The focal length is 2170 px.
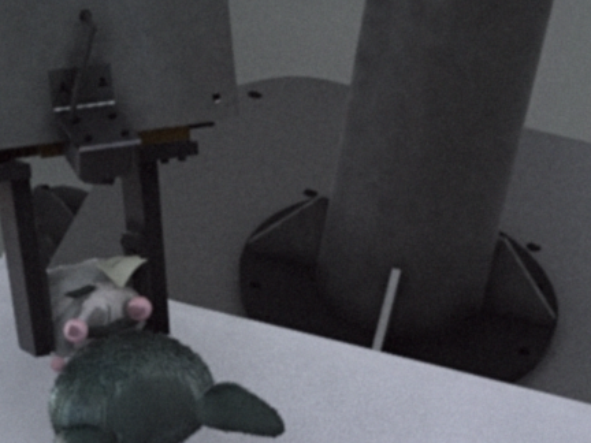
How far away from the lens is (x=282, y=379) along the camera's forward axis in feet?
3.57

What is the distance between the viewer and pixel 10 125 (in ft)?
3.01

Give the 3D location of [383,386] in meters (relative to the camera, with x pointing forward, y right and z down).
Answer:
(1.094, 0.045, 0.083)

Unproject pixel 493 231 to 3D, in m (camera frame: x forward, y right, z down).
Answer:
(1.603, 0.146, 0.008)

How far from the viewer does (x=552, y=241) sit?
1.77 metres

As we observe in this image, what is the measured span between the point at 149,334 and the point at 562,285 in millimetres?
836

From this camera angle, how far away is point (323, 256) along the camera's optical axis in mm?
1643

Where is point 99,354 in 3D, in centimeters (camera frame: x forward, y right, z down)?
(91.9, -8.3, 5.7)

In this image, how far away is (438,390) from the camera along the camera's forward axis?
1097mm

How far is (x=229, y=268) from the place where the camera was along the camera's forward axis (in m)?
1.68

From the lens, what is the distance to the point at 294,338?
1116 millimetres

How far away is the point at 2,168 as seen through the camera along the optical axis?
92.2 cm

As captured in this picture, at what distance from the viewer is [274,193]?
1.77m
